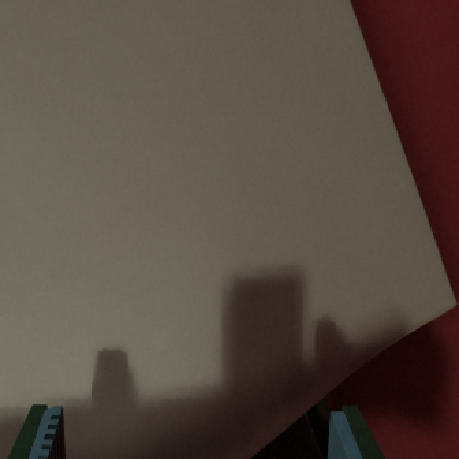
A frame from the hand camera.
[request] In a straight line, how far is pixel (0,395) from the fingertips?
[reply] About 76 mm.
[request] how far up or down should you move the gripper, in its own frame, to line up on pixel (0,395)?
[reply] 11 mm down.
